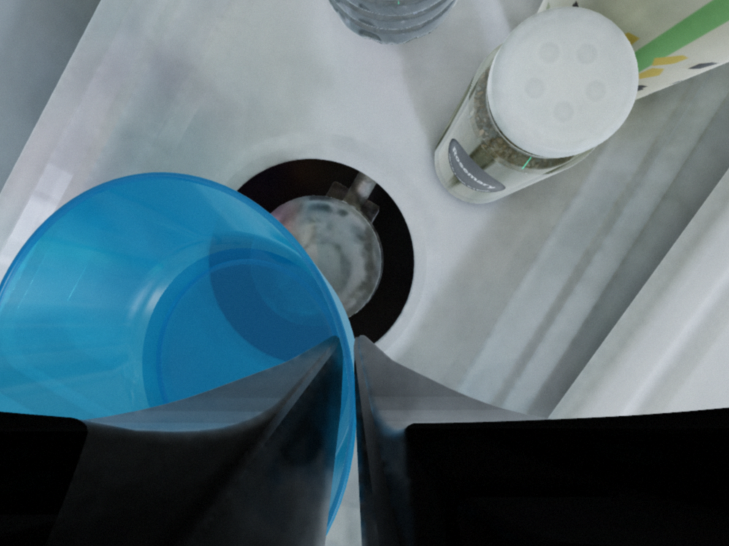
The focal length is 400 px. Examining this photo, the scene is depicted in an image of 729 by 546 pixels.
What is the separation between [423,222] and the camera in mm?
194

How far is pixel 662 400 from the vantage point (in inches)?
5.20

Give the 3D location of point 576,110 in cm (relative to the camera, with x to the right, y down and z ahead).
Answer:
(5.6, -4.3, 10.4)

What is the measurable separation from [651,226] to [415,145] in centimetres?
10.9

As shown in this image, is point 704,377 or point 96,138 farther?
point 96,138

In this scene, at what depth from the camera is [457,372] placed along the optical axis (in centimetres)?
19.8

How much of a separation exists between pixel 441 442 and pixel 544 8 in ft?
0.61

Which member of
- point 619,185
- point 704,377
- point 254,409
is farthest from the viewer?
point 619,185

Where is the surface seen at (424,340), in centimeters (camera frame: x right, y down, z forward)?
(3.0, 3.4, 19.8)

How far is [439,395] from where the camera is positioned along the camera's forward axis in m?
0.04

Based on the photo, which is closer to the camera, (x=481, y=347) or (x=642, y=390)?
(x=642, y=390)

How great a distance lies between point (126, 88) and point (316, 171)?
0.352ft

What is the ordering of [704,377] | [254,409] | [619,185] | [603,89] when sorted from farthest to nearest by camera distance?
1. [619,185]
2. [704,377]
3. [603,89]
4. [254,409]

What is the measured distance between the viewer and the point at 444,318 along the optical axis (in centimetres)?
19.7

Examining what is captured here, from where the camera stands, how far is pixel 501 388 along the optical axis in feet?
0.60

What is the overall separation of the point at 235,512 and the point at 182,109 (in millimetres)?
211

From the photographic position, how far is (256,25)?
193mm

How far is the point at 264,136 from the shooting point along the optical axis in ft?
0.64

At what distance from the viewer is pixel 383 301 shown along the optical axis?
0.25 meters

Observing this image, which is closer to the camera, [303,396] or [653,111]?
[303,396]

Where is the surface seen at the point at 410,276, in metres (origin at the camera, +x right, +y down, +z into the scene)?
(0.029, 0.002, 0.252)

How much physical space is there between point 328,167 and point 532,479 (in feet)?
0.78
